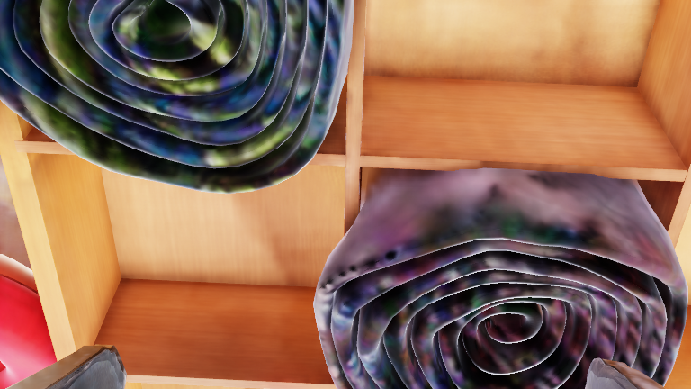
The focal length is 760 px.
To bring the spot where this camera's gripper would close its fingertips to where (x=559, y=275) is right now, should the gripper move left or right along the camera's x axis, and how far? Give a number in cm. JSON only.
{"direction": "right", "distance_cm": 4.7}

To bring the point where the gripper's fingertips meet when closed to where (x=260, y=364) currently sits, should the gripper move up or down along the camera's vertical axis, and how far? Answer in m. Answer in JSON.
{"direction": "down", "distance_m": 0.025}

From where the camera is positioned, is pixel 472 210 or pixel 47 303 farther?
pixel 47 303

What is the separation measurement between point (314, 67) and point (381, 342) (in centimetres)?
8.1

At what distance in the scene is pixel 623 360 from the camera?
7.44 inches

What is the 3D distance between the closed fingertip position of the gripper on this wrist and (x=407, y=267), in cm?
4.1

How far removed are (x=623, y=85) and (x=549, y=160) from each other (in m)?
0.052

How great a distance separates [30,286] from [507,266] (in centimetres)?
14.7

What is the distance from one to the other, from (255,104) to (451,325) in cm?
7.5

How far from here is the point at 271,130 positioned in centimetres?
17.0

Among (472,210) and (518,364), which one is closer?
(472,210)

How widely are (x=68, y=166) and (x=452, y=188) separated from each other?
111 millimetres

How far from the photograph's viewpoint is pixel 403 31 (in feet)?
0.705

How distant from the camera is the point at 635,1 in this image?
0.207 meters

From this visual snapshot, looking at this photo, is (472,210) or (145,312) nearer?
(472,210)

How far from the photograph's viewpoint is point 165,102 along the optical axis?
169 mm

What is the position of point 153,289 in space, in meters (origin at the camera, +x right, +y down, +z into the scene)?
(-0.068, 0.034, 0.268)

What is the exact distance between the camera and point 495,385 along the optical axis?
0.203 m

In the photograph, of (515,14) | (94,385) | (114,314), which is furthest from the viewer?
(114,314)

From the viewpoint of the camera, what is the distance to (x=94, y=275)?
244 millimetres

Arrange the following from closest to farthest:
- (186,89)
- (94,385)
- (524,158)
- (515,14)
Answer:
(94,385), (186,89), (524,158), (515,14)

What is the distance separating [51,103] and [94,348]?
6.2cm

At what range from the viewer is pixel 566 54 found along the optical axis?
8.55 inches

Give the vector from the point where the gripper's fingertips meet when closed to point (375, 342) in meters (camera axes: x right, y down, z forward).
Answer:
(0.005, 0.007, 0.044)

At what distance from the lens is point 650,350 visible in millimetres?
184

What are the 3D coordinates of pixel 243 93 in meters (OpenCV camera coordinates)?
(-0.022, -0.022, 0.166)

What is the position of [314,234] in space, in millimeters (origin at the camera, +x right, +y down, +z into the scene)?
(-11, 14, 258)
